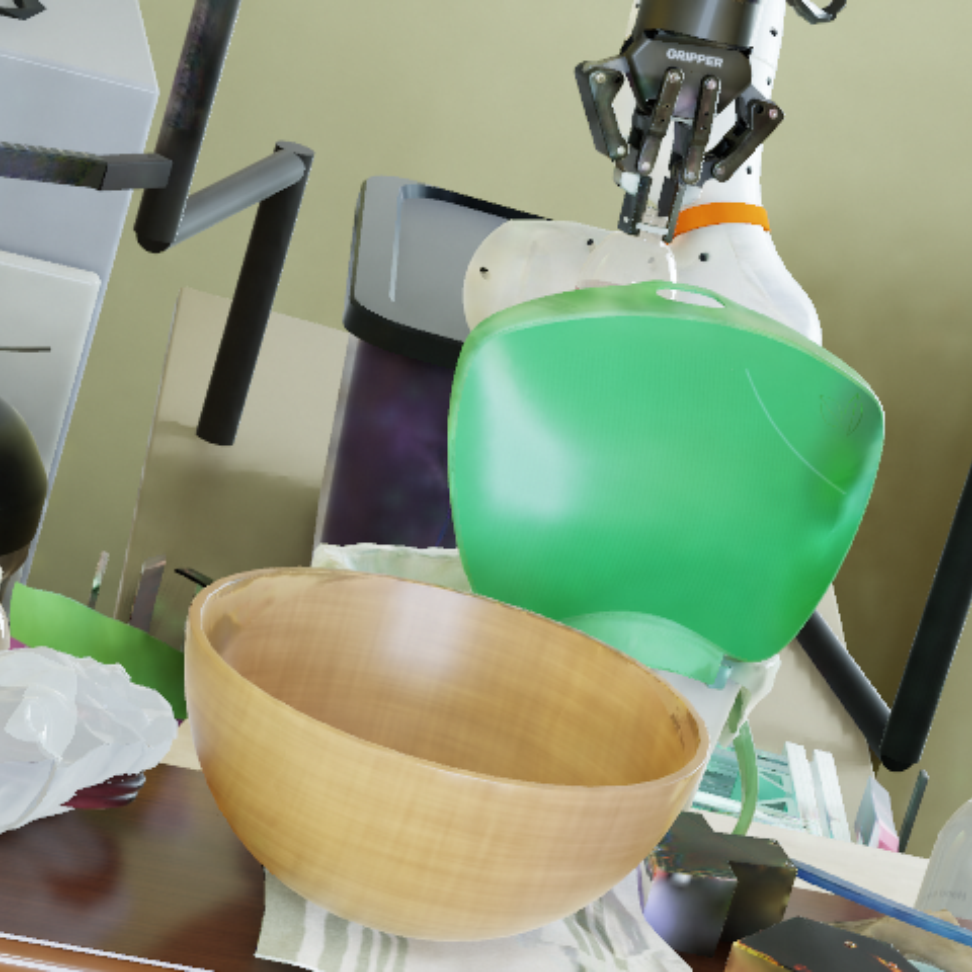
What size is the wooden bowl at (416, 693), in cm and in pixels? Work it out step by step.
Physical size ≈ 25.7 cm
Opposite edges: (186, 699), (671, 826)
Apparent size = √((671 - 186)² + (826 - 699)²) = 501 px
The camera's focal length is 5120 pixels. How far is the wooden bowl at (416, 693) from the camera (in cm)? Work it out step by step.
Distance = focal length · physical size / apparent size = 5120 · 25.7 / 501 = 262.6 cm
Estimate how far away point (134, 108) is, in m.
4.826
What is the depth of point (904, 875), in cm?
345.4
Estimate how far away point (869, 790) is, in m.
3.783
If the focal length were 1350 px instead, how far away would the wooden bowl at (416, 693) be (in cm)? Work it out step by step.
Distance = focal length · physical size / apparent size = 1350 · 25.7 / 501 = 69.3 cm
